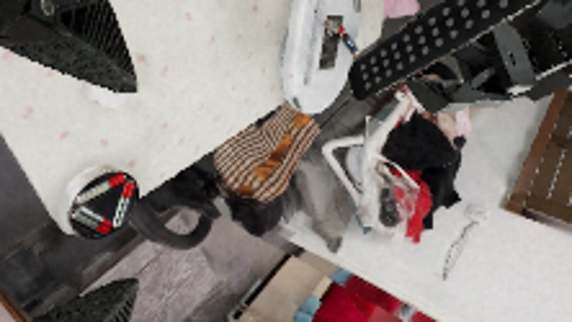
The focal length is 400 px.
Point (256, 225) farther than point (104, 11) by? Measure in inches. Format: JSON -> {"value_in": 57.3}
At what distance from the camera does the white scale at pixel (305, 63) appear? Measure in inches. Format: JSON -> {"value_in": 20.2}
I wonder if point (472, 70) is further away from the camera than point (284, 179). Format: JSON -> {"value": false}
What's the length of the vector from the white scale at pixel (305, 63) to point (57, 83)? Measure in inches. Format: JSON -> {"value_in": 11.5}
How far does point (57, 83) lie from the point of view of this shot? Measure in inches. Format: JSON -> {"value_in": 12.2}
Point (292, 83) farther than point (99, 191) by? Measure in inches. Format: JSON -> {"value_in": 6.1}
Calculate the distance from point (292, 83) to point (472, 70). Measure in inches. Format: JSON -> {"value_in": 8.5}
